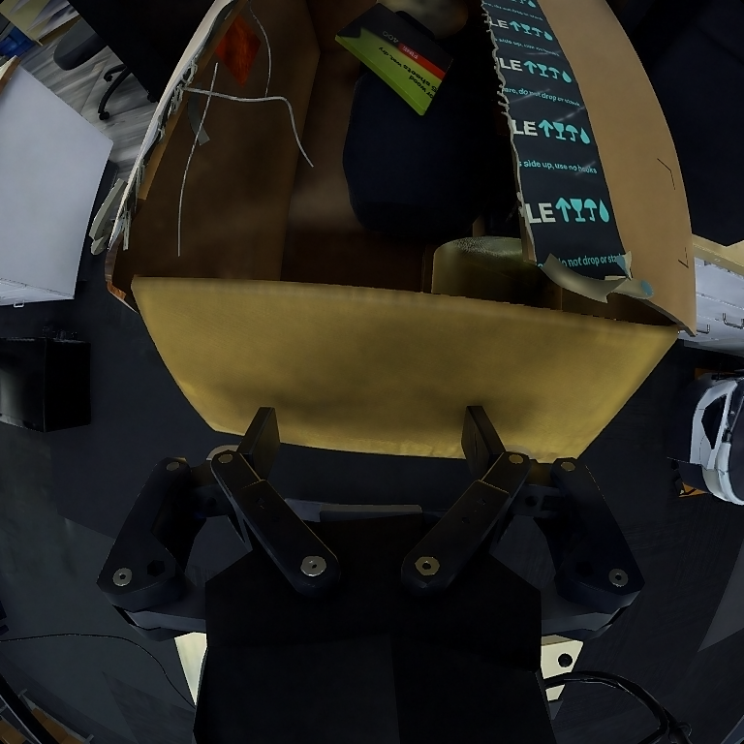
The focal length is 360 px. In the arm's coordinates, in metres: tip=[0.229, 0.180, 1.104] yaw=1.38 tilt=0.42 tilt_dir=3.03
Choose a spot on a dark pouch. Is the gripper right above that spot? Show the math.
Dark pouch: at (398, 162)
Spot straight below the gripper: (383, 379)
Offset right in the picture ≈ 0.018 m
Offset up in the picture ≈ 0.170 m
Picture right, in the arm's axes = (cos(yaw), sin(yaw)) = (cos(1.38), sin(1.38)) = (0.190, 0.982)
Picture up, in the arm's axes = (-sin(yaw), cos(yaw)) = (-0.982, 0.190)
Move = offset right · picture right + offset up · picture up = 0.018 · (0.190, 0.982) + 0.170 · (-0.982, 0.190) = (-0.164, 0.050) m
Goal = tip + move = (0.229, 0.180) + (-0.164, 0.050) = (0.065, 0.230) m
Distance to move = √((-0.164)² + 0.050²) = 0.171 m
Lined up (within 0.02 m)? 0.171 ≥ 0.02, so no
